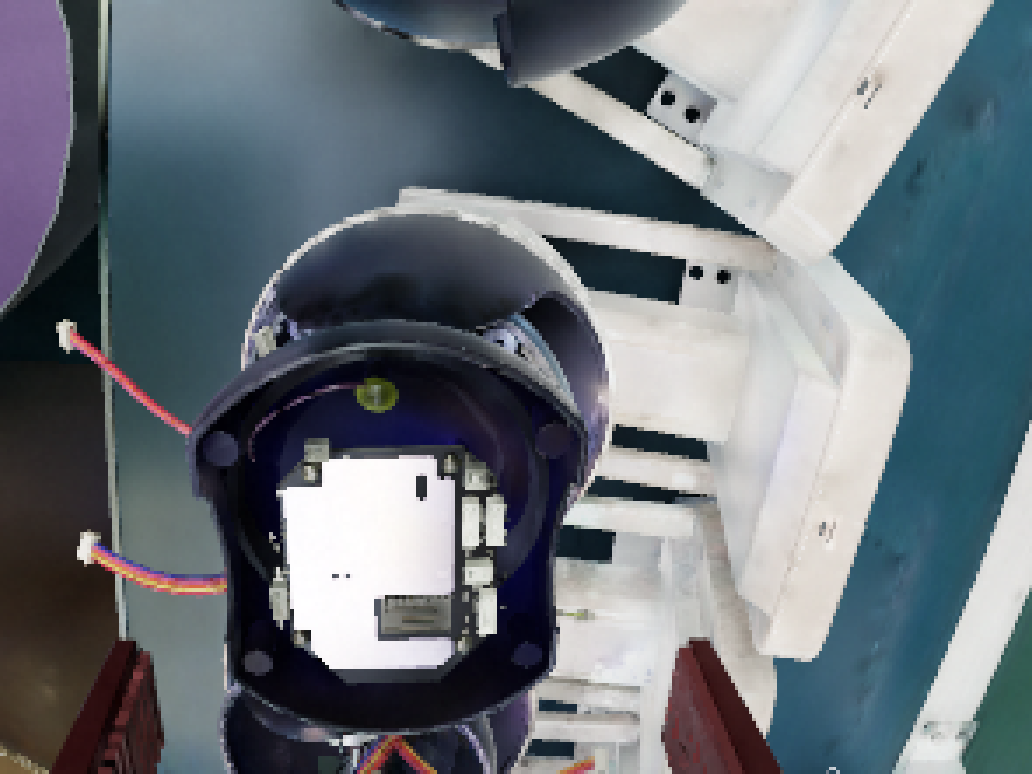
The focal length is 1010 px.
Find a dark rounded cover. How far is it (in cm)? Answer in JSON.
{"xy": [393, 593], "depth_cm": 24.1}
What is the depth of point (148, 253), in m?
0.39
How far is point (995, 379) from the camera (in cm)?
41.2
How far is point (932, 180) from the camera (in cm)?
37.0
